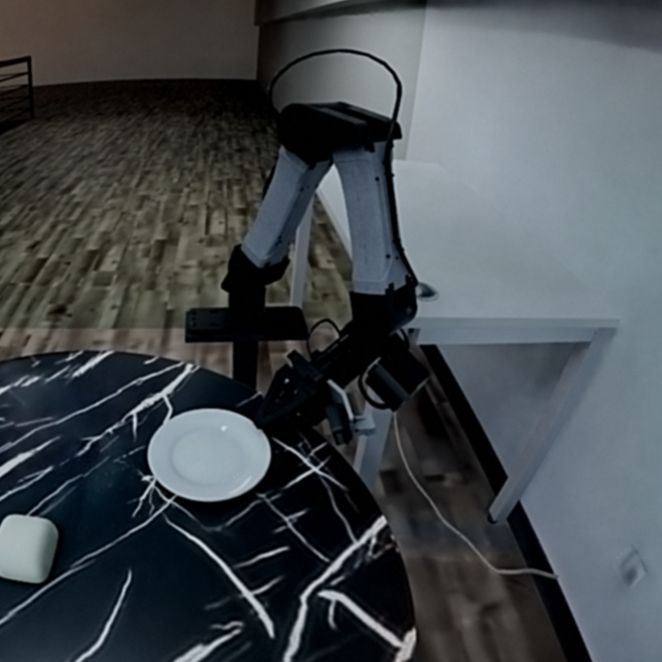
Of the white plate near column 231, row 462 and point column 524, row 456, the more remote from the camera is point column 524, row 456.
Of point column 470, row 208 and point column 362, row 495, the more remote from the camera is point column 470, row 208.
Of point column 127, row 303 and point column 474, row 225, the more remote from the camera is point column 127, row 303.
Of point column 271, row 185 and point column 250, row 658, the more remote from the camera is point column 271, row 185.
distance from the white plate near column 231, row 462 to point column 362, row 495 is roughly 17 cm
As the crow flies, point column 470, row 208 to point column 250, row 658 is 137 cm.
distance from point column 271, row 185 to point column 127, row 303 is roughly 174 cm
